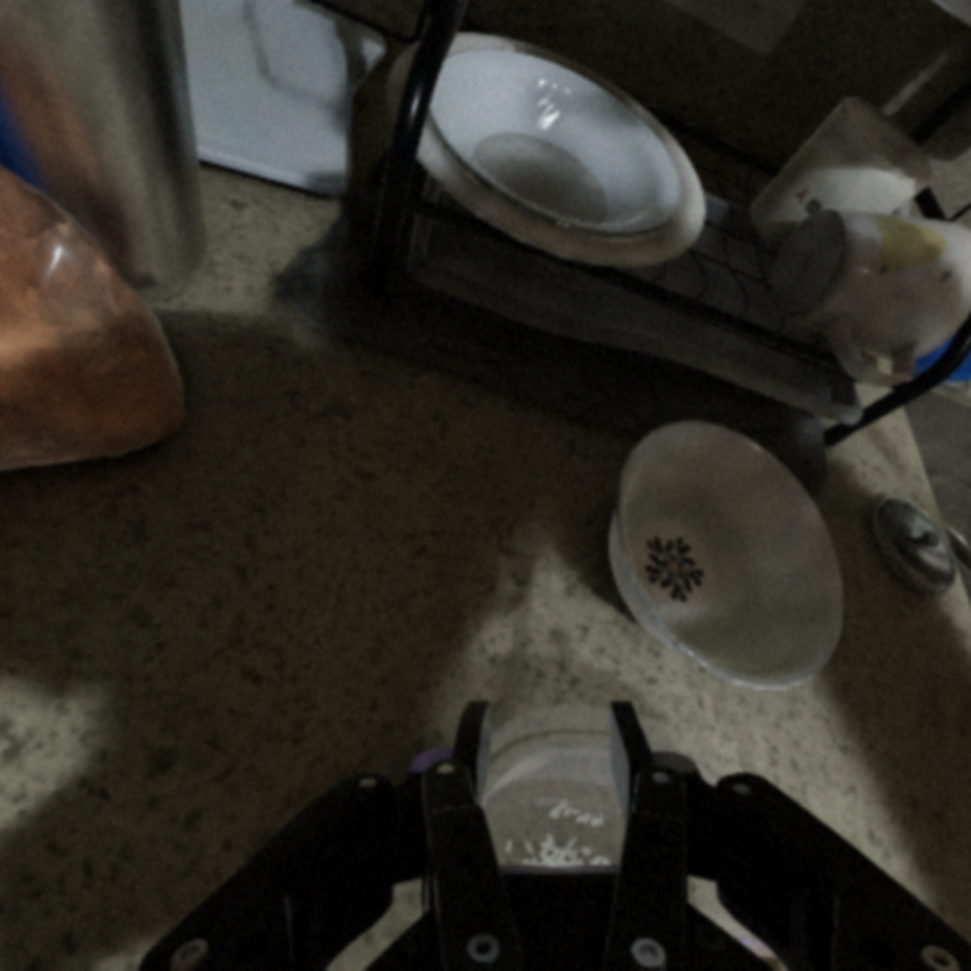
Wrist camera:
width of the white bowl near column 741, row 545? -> 14.7 centimeters
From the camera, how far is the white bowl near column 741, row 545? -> 35.4 centimeters
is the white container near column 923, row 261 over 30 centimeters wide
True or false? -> false
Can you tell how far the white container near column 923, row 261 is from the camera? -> 36.2 centimeters
